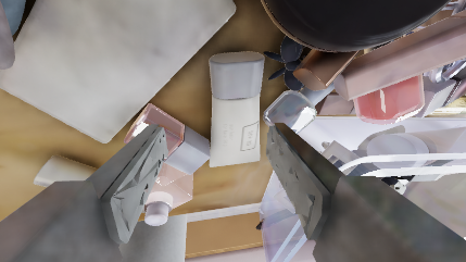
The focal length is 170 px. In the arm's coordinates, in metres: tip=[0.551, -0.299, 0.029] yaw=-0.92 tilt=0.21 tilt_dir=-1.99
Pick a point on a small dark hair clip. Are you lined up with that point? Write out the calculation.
Small dark hair clip: pixel (290, 54)
Going straight down, the gripper lands at: (207, 86)
Gap right in the picture ≈ 0.052 m
Gap up in the picture ≈ 0.024 m
Picture right, in the arm's axes = (cos(yaw), sin(yaw)) = (cos(-0.92), sin(-0.92)) = (0.606, -0.796)
Picture up, in the arm's axes = (-sin(yaw), cos(yaw)) = (0.796, 0.606)
Move = gap right · picture right + gap up · picture up = 0.052 · (0.606, -0.796) + 0.024 · (0.796, 0.606) = (0.051, -0.027) m
New position = tip + move = (0.551, -0.299) + (0.051, -0.027) = (0.602, -0.326) m
Length of the move = √(0.051² + (-0.027)²) = 0.058 m
Lined up (within 0.02 m)? 0.058 ≥ 0.02, so no
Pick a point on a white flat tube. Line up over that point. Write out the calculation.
White flat tube: pixel (228, 121)
Going straight down, the gripper lands at: (207, 86)
Gap right in the picture ≈ 0.013 m
Gap up in the picture ≈ -0.020 m
Picture right, in the arm's axes = (cos(yaw), sin(yaw)) = (cos(-0.92), sin(-0.92)) = (0.606, -0.796)
Picture up, in the arm's axes = (-sin(yaw), cos(yaw)) = (0.796, 0.606)
Move = gap right · picture right + gap up · picture up = 0.013 · (0.606, -0.796) + (-0.020) · (0.796, 0.606) = (-0.008, -0.022) m
New position = tip + move = (0.551, -0.299) + (-0.008, -0.022) = (0.543, -0.321) m
Length of the move = √((-0.008)² + (-0.022)²) = 0.023 m
Lined up to begin with (within 0.02 m)? 0.023 ≥ 0.02, so no
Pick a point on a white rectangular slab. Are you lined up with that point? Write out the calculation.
White rectangular slab: pixel (140, 22)
Going straight down, the gripper lands at: (207, 86)
Gap right in the picture ≈ -0.036 m
Gap up in the picture ≈ 0.042 m
Picture right, in the arm's axes = (cos(yaw), sin(yaw)) = (cos(-0.92), sin(-0.92)) = (0.606, -0.796)
Picture up, in the arm's axes = (-sin(yaw), cos(yaw)) = (0.796, 0.606)
Move = gap right · picture right + gap up · picture up = -0.036 · (0.606, -0.796) + 0.042 · (0.796, 0.606) = (0.012, 0.054) m
New position = tip + move = (0.551, -0.299) + (0.012, 0.054) = (0.563, -0.245) m
Length of the move = √(0.012² + 0.054²) = 0.055 m
Lined up (within 0.02 m)? 0.055 ≥ 0.02, so no
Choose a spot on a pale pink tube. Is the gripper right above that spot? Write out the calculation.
Pale pink tube: pixel (368, 66)
Going straight down, the gripper lands at: (207, 86)
Gap right in the picture ≈ 0.088 m
Gap up in the picture ≈ 0.021 m
Picture right, in the arm's axes = (cos(yaw), sin(yaw)) = (cos(-0.92), sin(-0.92)) = (0.606, -0.796)
Picture up, in the arm's axes = (-sin(yaw), cos(yaw)) = (0.796, 0.606)
Move = gap right · picture right + gap up · picture up = 0.088 · (0.606, -0.796) + 0.021 · (0.796, 0.606) = (0.070, -0.057) m
New position = tip + move = (0.551, -0.299) + (0.070, -0.057) = (0.621, -0.356) m
Length of the move = √(0.070² + (-0.057)²) = 0.090 m
Lined up (within 0.02 m)? 0.090 ≥ 0.02, so no
